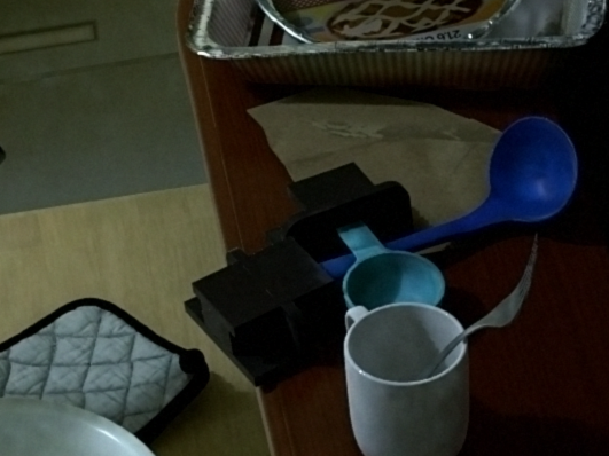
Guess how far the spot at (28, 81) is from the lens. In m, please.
The spot at (28, 81) sits about 3.1 m away.
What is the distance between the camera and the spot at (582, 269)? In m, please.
2.3 m, roughly.
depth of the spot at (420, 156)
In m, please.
2.4 m, roughly.
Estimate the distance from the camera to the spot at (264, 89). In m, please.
Roughly 2.5 m.
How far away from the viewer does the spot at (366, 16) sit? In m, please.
Roughly 2.5 m from the viewpoint.
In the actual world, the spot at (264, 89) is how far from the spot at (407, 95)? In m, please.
Roughly 0.1 m in a straight line.
